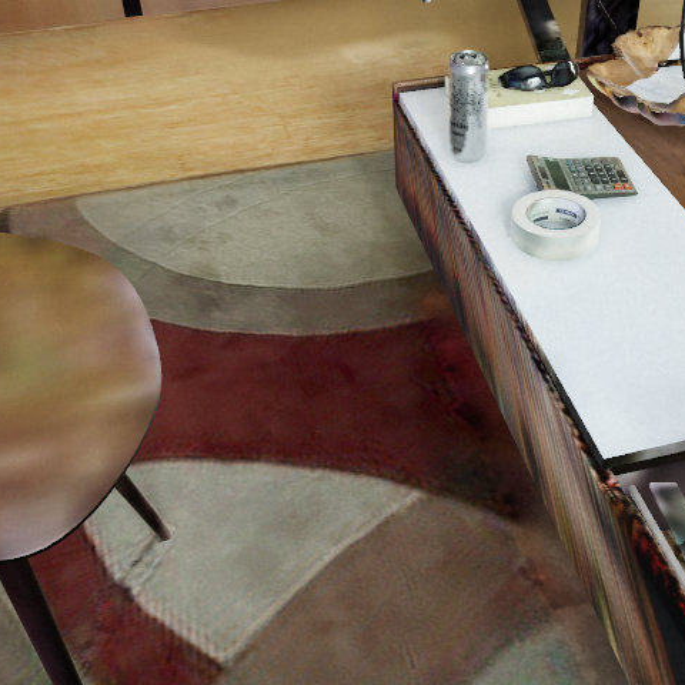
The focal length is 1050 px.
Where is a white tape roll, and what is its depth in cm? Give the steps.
Location: (575, 211)
Opposite edges: (511, 225), (599, 225)
Apparent size = 599 - 511 = 88 px
True size ≈ 11.4 cm
Depth = focal length × true size / apparent size = 1050 × 11.4 / 88 = 136.0 cm
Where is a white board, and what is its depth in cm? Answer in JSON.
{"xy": [624, 313], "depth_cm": 127.2}
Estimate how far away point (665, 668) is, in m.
0.99
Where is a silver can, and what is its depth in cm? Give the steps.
Location: (470, 144)
Opposite edges: (468, 50), (468, 164)
Apparent size = 164 - 50 = 114 px
True size ≈ 16.1 cm
Depth = focal length × true size / apparent size = 1050 × 16.1 / 114 = 148.3 cm
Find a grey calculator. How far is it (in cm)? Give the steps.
Location: (590, 176)
Opposite edges: (532, 176), (630, 179)
Apparent size = √((630 - 532)² + (179 - 176)²) = 98 px
True size ≈ 14.2 cm
Depth = focal length × true size / apparent size = 1050 × 14.2 / 98 = 152.1 cm
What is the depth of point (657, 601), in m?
0.99
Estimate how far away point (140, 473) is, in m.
1.61
